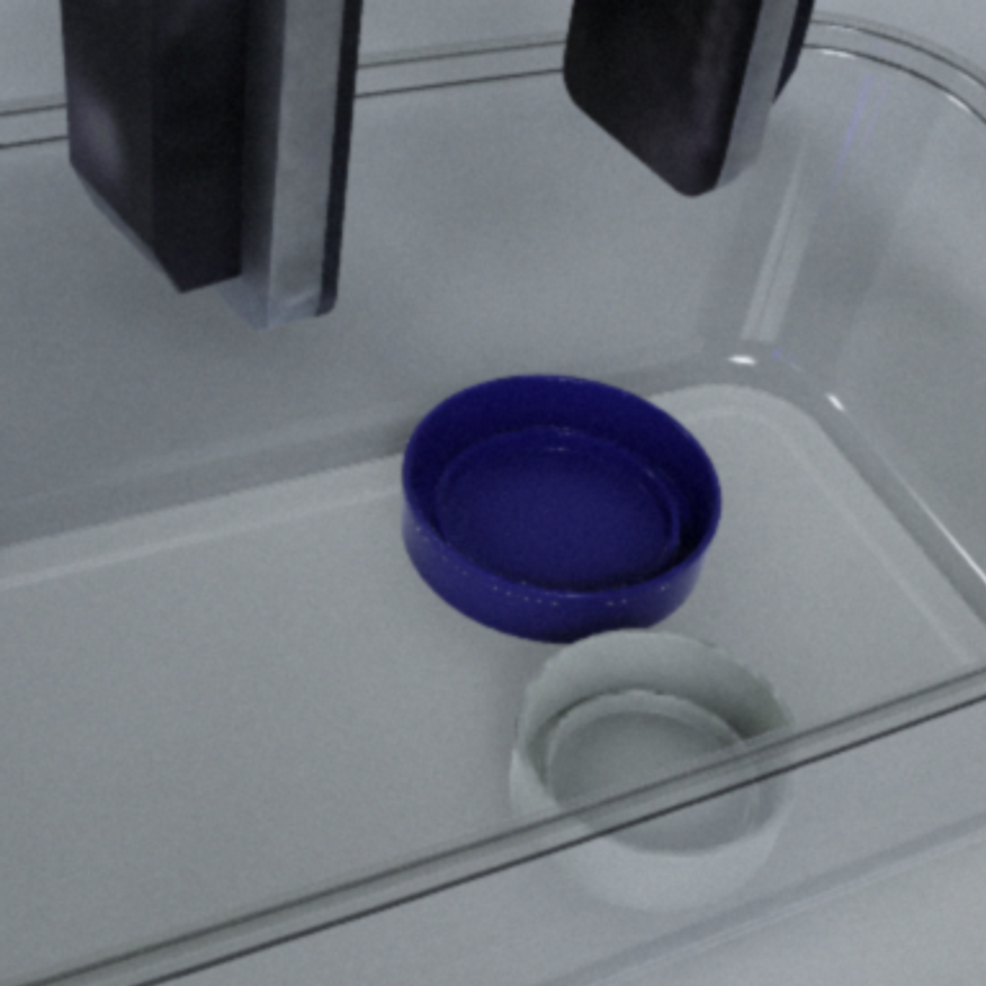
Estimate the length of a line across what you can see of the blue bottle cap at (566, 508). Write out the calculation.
Physical size ≈ 4.2 cm
Opposite edges: (401, 508), (720, 508)
Apparent size = 720 - 401 = 319 px
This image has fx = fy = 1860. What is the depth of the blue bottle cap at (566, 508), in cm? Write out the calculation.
Distance = focal length × physical size / apparent size = 1860 × 4.2 / 319 = 24.5 cm
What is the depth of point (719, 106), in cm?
16.5
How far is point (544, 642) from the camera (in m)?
0.232
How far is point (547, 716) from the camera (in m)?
0.221
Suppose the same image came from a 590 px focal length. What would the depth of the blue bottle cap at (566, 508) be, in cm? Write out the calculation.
Distance = focal length × physical size / apparent size = 590 × 4.2 / 319 = 7.8 cm
